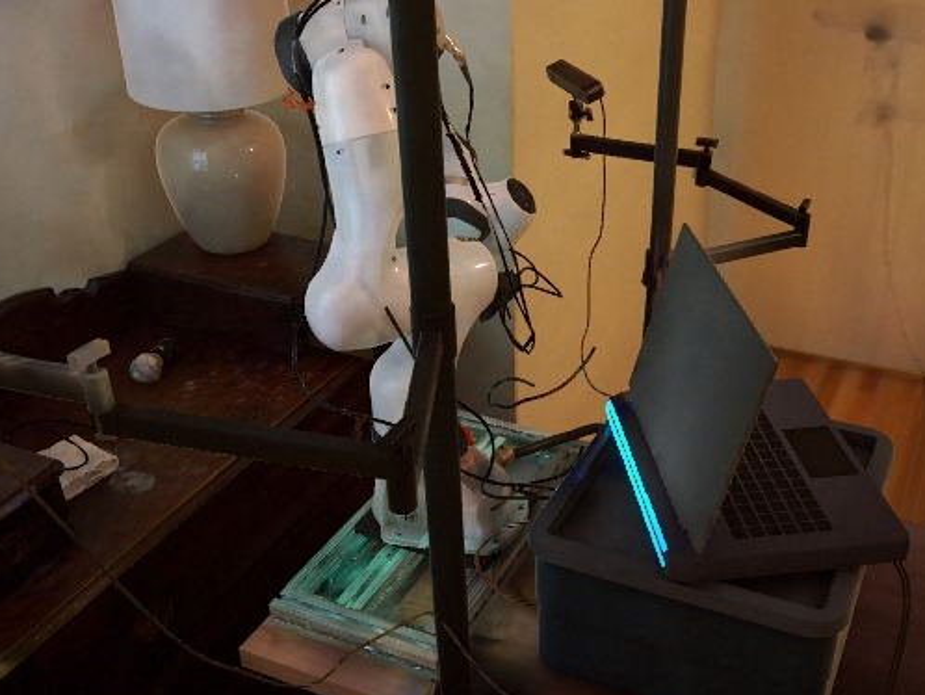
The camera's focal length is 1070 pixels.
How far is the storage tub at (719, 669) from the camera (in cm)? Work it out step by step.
Real size ≈ 35.7 cm
Edges: (537, 645), (841, 655)
Size in pixels = √((841 - 537)² + (655 - 645)²) = 304 px
Depth = focal length · real size / size in pixels = 1070 · 35.7 / 304 = 125.7 cm
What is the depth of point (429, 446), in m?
1.030
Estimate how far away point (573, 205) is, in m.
2.362
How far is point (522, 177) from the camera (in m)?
2.077
